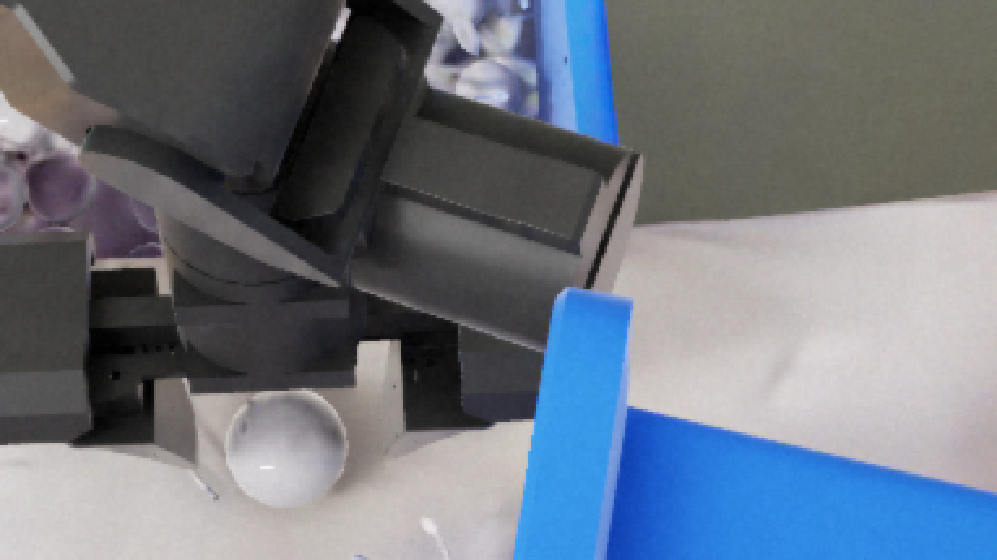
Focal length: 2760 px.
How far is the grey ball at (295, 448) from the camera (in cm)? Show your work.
Physical span ≈ 3.8 cm
Edge pixels: (226, 448), (345, 448)
Span in the image = 345 - 226 = 119 px
Distance = focal length * physical span / span in the image = 2760 * 3.8 / 119 = 88.1 cm
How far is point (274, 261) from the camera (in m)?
0.691
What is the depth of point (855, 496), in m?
0.501
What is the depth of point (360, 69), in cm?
69.7
